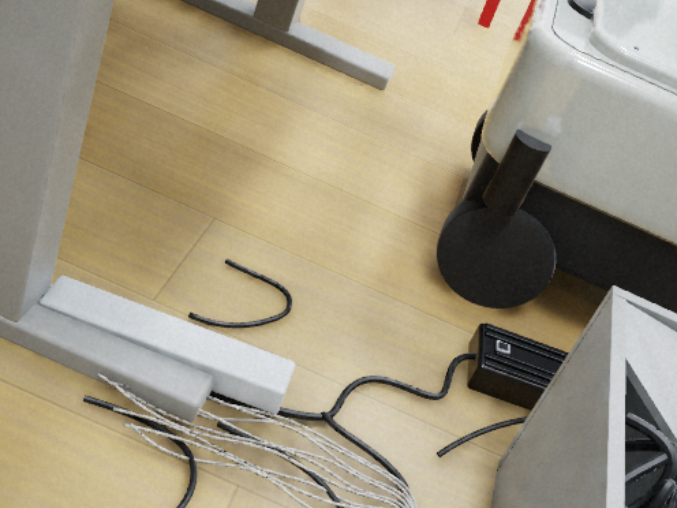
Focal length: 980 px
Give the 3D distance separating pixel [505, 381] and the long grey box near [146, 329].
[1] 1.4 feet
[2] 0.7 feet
[1]
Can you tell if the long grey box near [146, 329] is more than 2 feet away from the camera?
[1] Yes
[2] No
[1]
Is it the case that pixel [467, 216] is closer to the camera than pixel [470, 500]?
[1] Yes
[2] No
[2]
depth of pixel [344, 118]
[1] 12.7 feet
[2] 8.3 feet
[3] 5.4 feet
[3]
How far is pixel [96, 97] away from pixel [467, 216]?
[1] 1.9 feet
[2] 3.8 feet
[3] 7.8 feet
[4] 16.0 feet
[1]
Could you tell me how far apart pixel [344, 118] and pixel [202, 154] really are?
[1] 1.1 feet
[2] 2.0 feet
[1]
